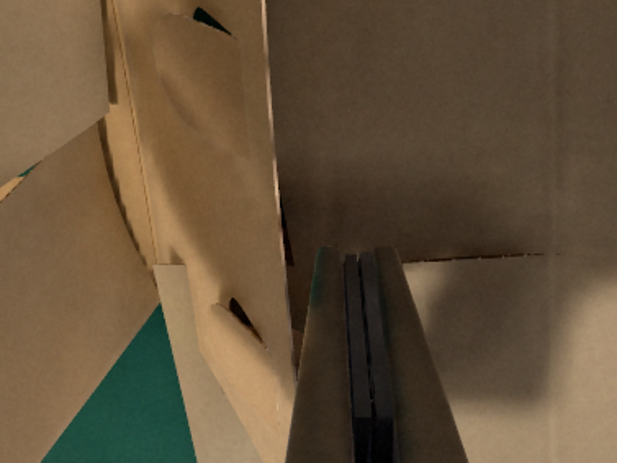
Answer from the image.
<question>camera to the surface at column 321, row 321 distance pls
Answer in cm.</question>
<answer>It's about 12.5 cm away.</answer>
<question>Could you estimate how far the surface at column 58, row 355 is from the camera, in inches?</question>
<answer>7.7 in from the camera.</answer>
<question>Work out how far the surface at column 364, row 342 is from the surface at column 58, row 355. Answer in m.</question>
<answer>~0.097 m</answer>
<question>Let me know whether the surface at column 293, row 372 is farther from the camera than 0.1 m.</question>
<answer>yes</answer>
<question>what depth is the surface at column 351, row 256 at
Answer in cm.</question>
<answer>Roughly 14.9 cm from the viewpoint.</answer>
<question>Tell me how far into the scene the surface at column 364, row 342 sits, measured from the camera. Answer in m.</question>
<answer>Looks like 0.122 m.</answer>
